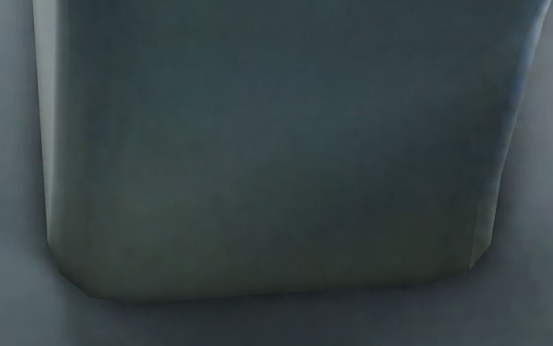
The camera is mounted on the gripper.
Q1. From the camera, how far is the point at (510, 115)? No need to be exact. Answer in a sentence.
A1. Along the camera's viewing axis, the point at (510, 115) is 11 cm out.

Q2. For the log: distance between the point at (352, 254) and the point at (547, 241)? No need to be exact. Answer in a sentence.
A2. The point at (547, 241) lies at a distance from the point at (352, 254) of about 2 cm.

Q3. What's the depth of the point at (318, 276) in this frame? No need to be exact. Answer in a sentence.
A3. Relative to the camera, the point at (318, 276) sits at a depth of 12 cm.

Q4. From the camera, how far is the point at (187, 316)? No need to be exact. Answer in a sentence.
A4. The z-distance from the camera to the point at (187, 316) is 11 cm.

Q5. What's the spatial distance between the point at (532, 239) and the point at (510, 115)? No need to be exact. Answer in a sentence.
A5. The estimated distance from the point at (510, 115) to the point at (532, 239) is 2 cm.

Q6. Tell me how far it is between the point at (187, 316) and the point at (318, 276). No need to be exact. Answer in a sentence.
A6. In the real scene, the point at (187, 316) and the point at (318, 276) are separated by 1 cm, point to point.

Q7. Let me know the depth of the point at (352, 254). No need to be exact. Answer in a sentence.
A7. The point at (352, 254) sits 11 cm from the camera.

